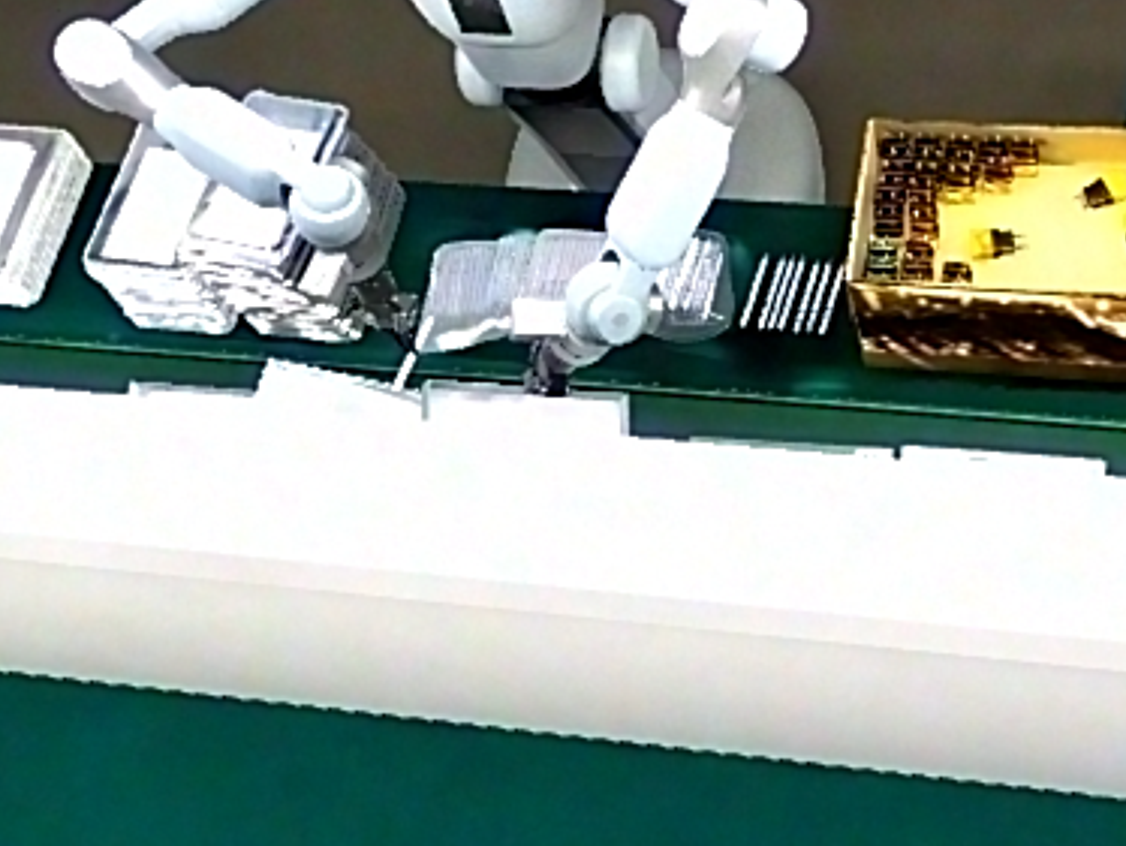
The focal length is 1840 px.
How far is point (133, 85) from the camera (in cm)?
227.4
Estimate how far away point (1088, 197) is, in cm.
240.5
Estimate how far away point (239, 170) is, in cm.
224.0
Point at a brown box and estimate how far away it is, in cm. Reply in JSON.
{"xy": [1094, 323], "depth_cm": 230.3}
